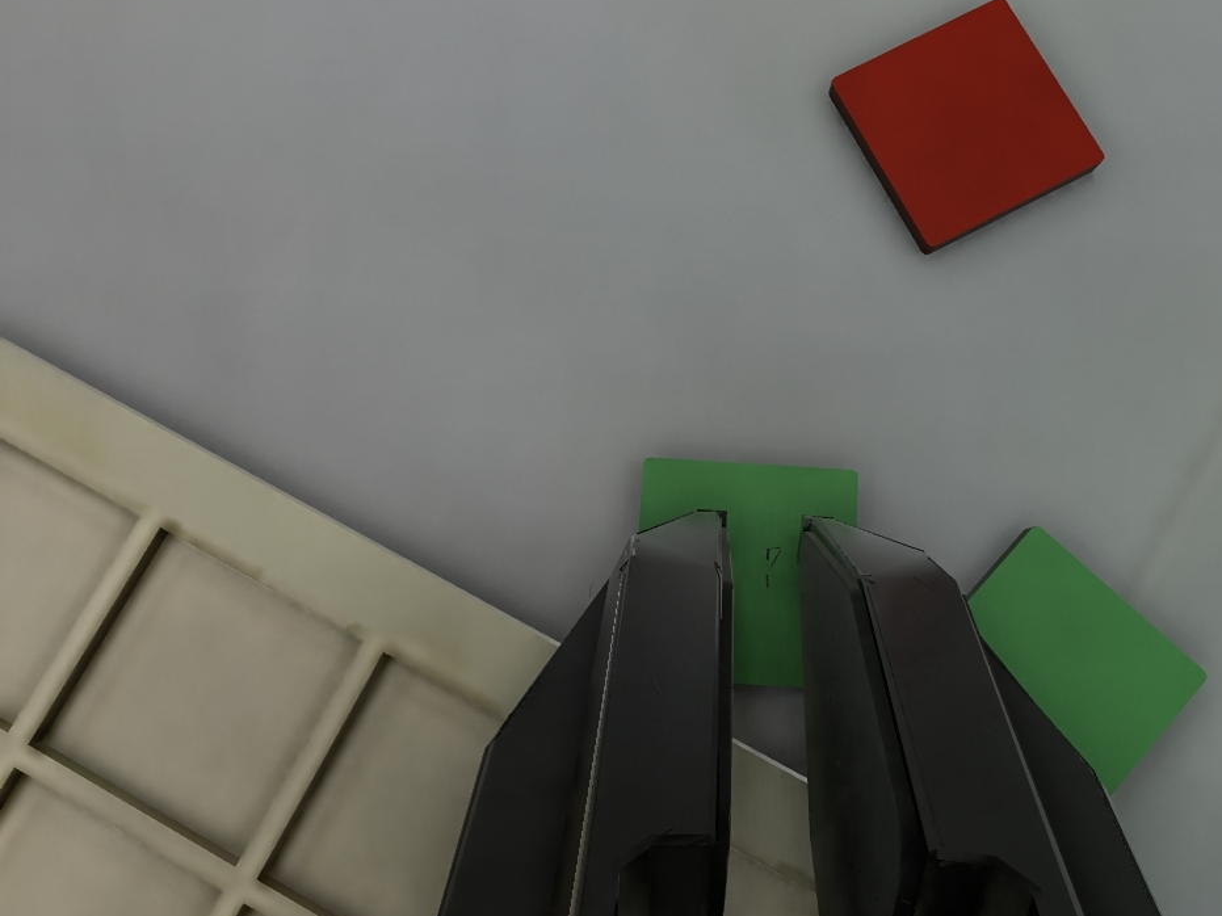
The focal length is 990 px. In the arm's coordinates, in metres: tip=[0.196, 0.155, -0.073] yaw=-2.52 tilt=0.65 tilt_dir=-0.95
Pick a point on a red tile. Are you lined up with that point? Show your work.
Red tile: at (1011, 127)
Going straight down, the gripper lands at: (758, 535)
Error right in the image ≈ 0.028 m
Error up in the image ≈ 0.051 m
Image right, in the arm's axes = (cos(yaw), sin(yaw)) = (cos(-2.52), sin(-2.52)) = (-0.813, -0.582)
Image up, in the arm's axes = (-sin(yaw), cos(yaw)) = (0.582, -0.813)
Move = error right * image right + error up * image up = 0.028 * (-0.813, -0.582) + 0.051 * (0.582, -0.813) = (0.007, -0.058) m
New position = tip + move = (0.196, 0.155) + (0.007, -0.058) = (0.203, 0.097) m
Length of the move = sqrt(0.007^2 + (-0.058)^2) = 0.058 m
Lined up (within 0.02 m)? 0.058 >= 0.02, so no
